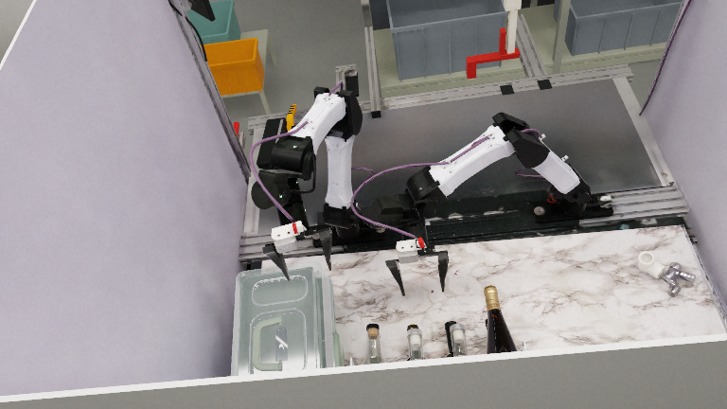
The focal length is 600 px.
In this image, the depth of the dark wine bottle at 497,337 is roughly 1.25 m.
Of the clear bottle at 461,334 and point 635,178, the more distant from the viewpoint is point 635,178.
Out of the small white pipe elbow at 656,271 and point 364,126, closest to the camera is the small white pipe elbow at 656,271.
The dark wine bottle at 497,337 and the small white pipe elbow at 656,271 are 0.49 m apart.
Point 597,261 sits 1.52 m from the camera.
The clear bottle at 461,334 and point 588,267 are 0.45 m apart.
By my estimate, point 203,128 is 1.52 m from the camera.
